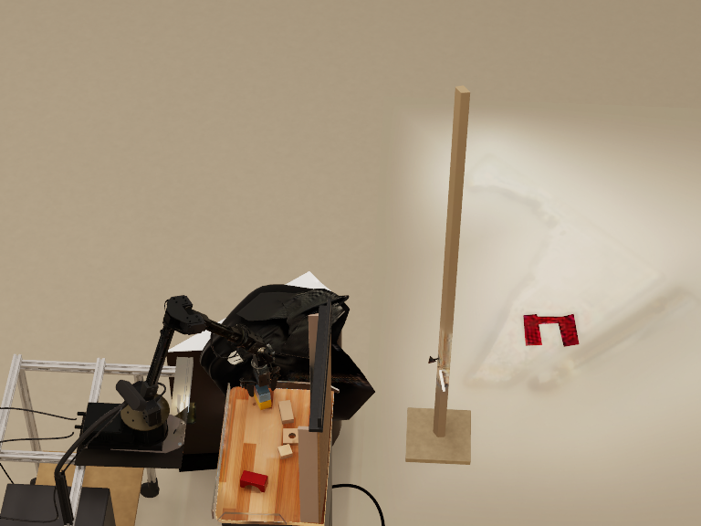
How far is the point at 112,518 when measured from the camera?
4.20 metres

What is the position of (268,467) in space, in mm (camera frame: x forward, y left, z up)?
(4107, 195, -486)

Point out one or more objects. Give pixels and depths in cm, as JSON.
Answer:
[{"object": "red arch", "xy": [258, 481], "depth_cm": 404.1}]

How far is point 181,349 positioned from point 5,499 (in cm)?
59.4

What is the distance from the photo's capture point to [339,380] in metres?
4.49

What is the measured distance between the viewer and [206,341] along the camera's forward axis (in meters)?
4.42

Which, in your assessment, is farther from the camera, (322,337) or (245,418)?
(245,418)

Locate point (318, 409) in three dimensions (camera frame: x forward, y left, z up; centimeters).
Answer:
(376.4, 7.1, -32.0)

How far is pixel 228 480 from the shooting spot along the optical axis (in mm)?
4079

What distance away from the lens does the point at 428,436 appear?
189.78 inches

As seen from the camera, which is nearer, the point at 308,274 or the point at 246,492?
the point at 246,492

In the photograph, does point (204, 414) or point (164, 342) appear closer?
point (164, 342)

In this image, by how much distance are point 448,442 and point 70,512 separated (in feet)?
4.17

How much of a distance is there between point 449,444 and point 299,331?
2.271 feet

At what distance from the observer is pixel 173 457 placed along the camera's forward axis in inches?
160.26

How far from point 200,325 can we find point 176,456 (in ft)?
1.29

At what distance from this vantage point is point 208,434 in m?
4.66

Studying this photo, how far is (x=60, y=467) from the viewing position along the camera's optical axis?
12.438 feet
